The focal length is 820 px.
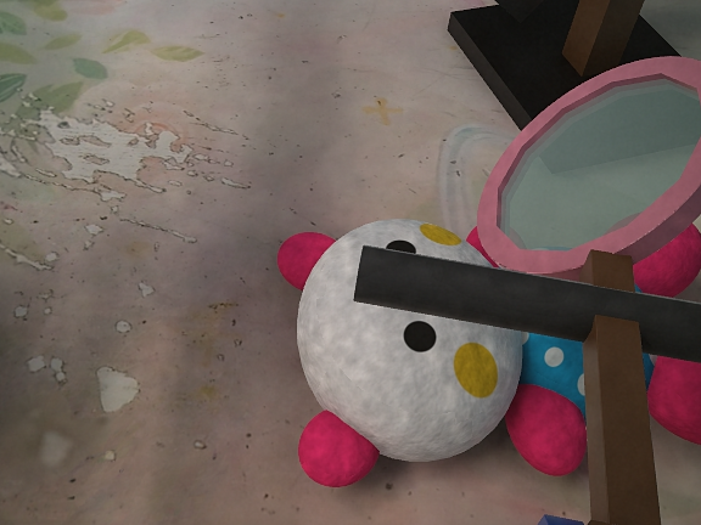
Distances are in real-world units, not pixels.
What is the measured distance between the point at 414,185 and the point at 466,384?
0.545 ft

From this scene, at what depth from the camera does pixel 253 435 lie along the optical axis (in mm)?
338

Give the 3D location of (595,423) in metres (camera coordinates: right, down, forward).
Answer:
(0.062, 0.041, 0.209)

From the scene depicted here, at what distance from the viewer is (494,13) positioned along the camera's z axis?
0.528m

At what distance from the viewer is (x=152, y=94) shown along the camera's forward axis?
473 millimetres

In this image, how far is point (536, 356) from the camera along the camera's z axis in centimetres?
32.8

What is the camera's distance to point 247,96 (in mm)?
479

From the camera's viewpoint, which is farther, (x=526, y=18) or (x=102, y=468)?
(x=526, y=18)

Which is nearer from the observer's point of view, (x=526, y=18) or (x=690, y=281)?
(x=690, y=281)

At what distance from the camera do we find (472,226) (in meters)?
0.426

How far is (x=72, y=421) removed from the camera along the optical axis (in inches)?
13.19

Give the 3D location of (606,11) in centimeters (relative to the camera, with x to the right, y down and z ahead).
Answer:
(14.1, -13.9, 45.9)

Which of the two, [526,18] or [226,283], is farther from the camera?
[526,18]

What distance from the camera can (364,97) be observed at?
0.487 metres

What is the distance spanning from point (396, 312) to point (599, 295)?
93 millimetres

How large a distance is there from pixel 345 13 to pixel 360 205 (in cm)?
17.6
